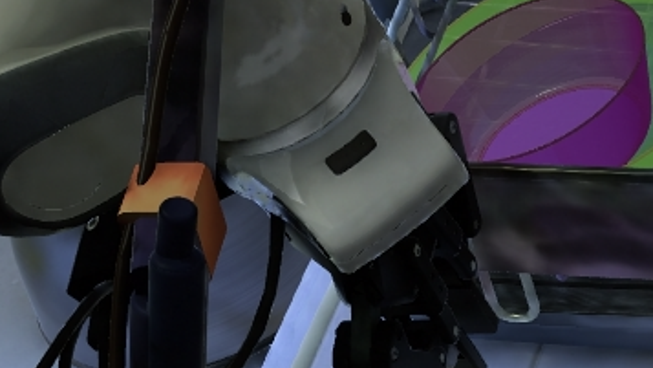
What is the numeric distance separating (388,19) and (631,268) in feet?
0.690

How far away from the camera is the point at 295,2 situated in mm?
1169

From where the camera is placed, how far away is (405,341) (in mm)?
1304

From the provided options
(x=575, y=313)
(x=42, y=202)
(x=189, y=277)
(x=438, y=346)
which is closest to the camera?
(x=189, y=277)

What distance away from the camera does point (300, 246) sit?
4.225ft

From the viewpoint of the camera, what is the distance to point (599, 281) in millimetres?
1461

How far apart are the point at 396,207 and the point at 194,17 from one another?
0.849 feet

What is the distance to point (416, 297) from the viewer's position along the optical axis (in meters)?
1.327

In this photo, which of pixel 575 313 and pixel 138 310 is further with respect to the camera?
pixel 575 313

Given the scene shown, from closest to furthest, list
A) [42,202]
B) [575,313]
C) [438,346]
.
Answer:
[42,202], [438,346], [575,313]

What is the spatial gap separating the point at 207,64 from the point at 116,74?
207 millimetres

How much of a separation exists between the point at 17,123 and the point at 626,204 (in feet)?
1.120

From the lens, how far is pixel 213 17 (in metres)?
0.962

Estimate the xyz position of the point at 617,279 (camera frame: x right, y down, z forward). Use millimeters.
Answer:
(137, 45, 1459)

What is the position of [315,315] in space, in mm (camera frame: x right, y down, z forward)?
(-5, 65, 1539)

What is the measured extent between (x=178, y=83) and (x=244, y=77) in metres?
0.257

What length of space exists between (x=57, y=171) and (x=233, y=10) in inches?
3.50

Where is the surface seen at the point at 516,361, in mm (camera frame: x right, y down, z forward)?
(90, 84, 1469)

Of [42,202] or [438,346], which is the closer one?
[42,202]

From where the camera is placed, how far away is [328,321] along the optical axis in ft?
4.996

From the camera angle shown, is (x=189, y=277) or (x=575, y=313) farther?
(x=575, y=313)

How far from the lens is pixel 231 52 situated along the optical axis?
3.826ft

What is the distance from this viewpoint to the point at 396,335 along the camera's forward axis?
1.297 m
